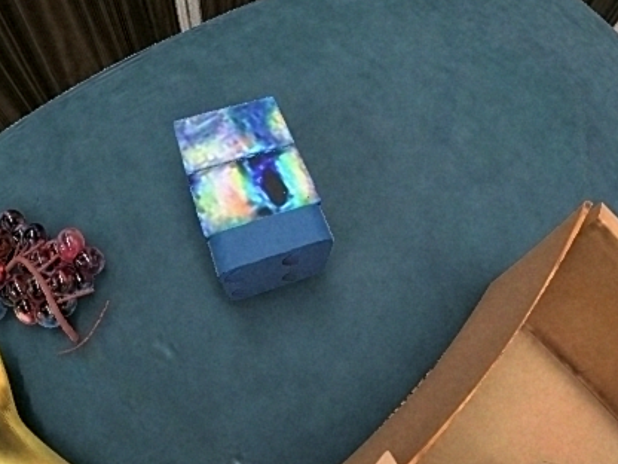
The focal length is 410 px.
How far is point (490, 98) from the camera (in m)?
0.331
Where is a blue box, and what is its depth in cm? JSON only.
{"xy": [256, 180], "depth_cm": 20.4}
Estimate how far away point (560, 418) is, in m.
0.210
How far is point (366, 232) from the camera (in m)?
0.264
